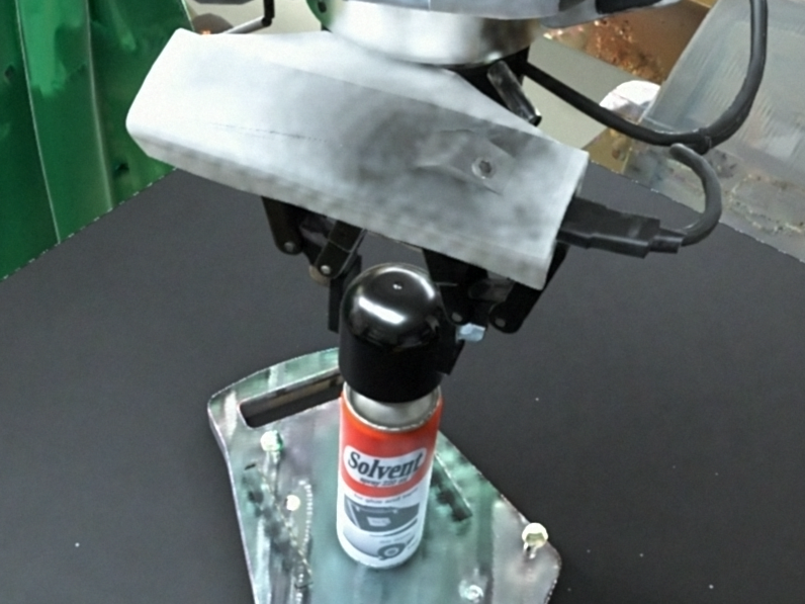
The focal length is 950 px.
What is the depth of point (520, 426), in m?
0.684
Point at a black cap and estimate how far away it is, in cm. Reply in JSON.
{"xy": [381, 354], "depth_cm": 42.4}
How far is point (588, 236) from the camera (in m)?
0.262
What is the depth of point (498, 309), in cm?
39.5
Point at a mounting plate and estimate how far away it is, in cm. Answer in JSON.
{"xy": [473, 576], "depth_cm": 58.0}
